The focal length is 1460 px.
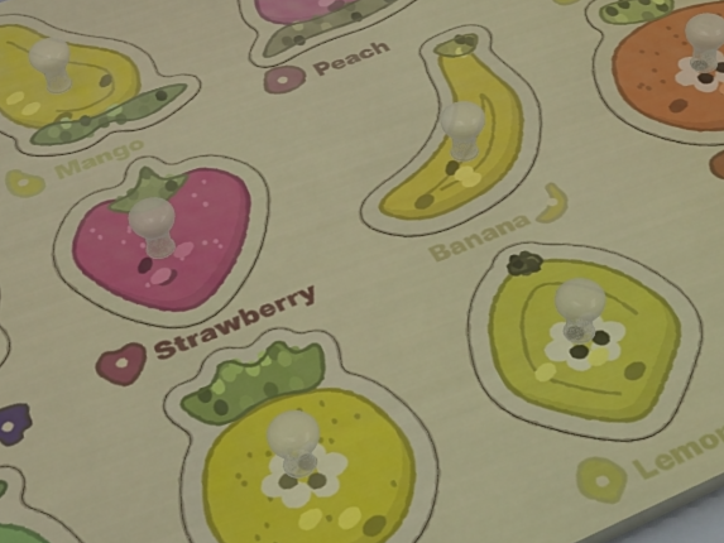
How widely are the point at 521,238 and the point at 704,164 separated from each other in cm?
5.0

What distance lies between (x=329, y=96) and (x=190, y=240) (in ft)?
0.192

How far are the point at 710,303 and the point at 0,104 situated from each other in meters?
0.194

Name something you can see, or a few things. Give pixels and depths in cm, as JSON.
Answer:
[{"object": "fruit puzzle board", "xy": [66, 399], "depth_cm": 32.4}]

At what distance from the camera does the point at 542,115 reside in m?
0.370

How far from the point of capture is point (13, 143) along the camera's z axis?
38.1 cm

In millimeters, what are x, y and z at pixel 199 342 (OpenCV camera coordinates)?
(-37, 16, 331)

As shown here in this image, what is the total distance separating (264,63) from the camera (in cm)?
39.3

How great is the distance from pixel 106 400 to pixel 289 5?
139 mm

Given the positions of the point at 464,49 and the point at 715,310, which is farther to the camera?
the point at 464,49

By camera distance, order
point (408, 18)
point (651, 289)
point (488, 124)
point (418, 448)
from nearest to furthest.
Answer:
point (418, 448), point (651, 289), point (488, 124), point (408, 18)

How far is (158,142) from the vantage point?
37.6 cm

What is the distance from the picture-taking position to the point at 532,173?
1.171 feet

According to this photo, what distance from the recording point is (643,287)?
1.083 ft

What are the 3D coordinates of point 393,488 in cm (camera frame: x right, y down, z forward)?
(0.7, 4.5, 30.1)

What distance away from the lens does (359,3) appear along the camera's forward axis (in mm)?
406

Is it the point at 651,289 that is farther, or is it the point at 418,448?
the point at 651,289

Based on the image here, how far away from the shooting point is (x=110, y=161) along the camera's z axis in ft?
1.225
